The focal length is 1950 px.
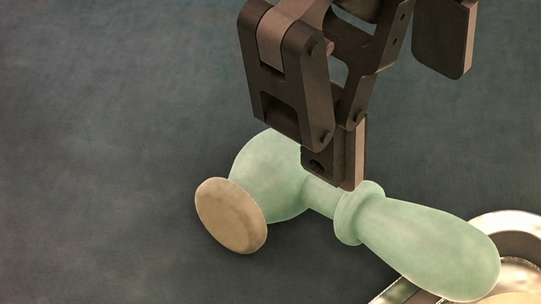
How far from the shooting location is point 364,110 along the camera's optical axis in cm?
64.0

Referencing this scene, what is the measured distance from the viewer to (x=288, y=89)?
1.968 ft

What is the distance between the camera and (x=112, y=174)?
819mm

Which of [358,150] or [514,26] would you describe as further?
[514,26]

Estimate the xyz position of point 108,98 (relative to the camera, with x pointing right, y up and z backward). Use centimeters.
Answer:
(-7.1, 2.3, -84.9)

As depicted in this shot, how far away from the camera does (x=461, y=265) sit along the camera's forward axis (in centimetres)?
72.1

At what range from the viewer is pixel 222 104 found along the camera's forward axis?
0.843 meters

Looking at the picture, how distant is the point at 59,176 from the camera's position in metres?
0.820

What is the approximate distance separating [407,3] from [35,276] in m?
0.239

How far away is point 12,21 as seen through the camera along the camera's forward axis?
34.89 inches

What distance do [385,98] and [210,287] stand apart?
0.125 metres

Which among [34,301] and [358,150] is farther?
[34,301]

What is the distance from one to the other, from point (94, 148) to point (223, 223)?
0.087 metres

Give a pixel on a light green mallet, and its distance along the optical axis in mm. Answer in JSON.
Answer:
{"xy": [468, 260], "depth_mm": 721}

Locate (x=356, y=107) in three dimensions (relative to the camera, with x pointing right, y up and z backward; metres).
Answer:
(0.028, 0.014, -0.633)

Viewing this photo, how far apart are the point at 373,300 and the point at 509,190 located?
0.286 feet

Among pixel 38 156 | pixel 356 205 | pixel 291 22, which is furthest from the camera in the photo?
pixel 38 156

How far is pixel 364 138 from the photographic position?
2.148 ft
